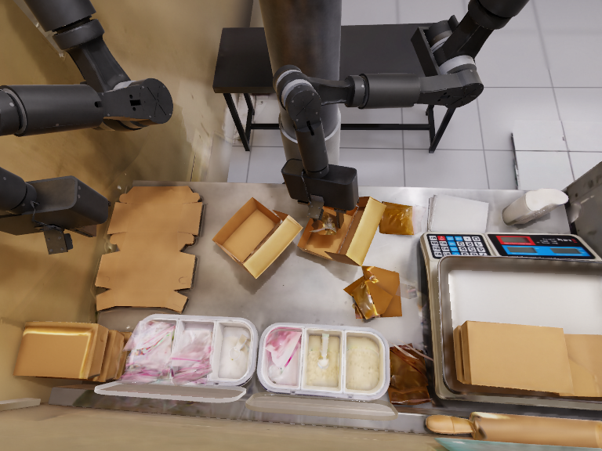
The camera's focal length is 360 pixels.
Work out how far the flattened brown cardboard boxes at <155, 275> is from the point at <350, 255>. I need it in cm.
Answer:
45.9 cm
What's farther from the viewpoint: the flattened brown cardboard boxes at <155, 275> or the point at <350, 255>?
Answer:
the flattened brown cardboard boxes at <155, 275>
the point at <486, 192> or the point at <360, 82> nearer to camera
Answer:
the point at <360, 82>
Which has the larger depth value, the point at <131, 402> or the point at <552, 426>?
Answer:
the point at <131, 402>
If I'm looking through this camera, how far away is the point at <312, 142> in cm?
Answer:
60.1 cm
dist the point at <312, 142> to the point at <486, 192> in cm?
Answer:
51.0 cm
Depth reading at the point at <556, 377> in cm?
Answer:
53.0 cm
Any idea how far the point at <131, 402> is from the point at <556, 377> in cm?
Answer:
71.6 cm
